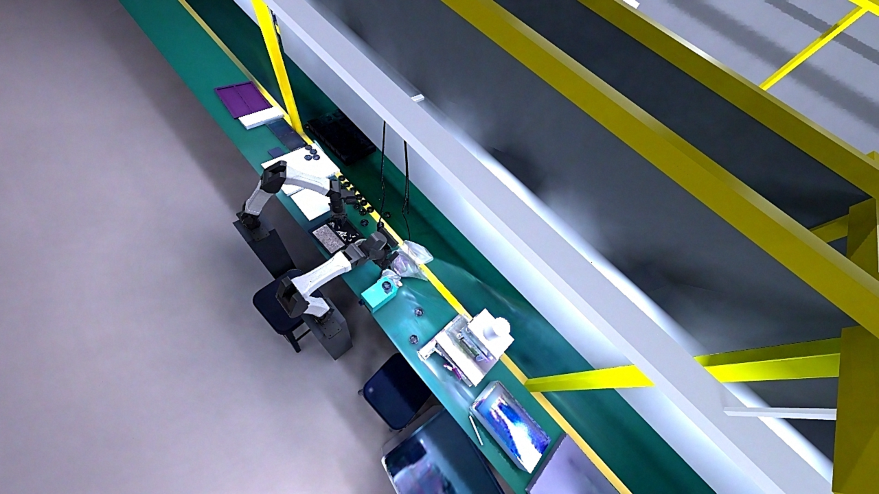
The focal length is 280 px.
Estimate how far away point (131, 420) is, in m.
1.529
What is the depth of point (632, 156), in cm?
53.7
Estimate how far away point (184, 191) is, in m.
2.206
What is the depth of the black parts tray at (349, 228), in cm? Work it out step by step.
Actual size: about 20.1 cm
Opposite edges: (319, 244), (352, 223)
Size in the image = sqrt((352 - 319)^2 + (244 - 223)^2) = 39 px
Depth = focal length * actual size / size in the image = 280 * 20.1 / 39 = 144.3 cm
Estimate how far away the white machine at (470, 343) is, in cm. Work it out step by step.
Actual size: about 28.1 cm
Opposite edges: (447, 324), (494, 364)
Size in the image = sqrt((494 - 447)^2 + (364 - 324)^2) = 62 px
Depth = focal length * actual size / size in the image = 280 * 28.1 / 62 = 126.9 cm
